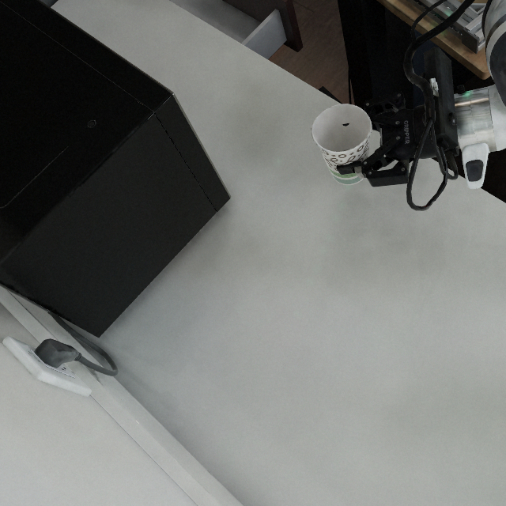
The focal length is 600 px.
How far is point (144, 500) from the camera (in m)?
0.607
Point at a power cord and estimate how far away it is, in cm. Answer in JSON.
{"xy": [103, 370], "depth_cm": 82.7}
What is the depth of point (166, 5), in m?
1.218
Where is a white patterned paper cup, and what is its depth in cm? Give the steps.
Pixel: (343, 141)
Edges: (322, 155), (372, 130)
Span in the image = sqrt((372 - 322)^2 + (155 - 130)^2) = 56 px
Real span ≈ 8.1 cm
Depth = focal length * real span / span in the image = 600 * 8.1 / 56 = 86.8 cm
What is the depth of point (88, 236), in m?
0.774
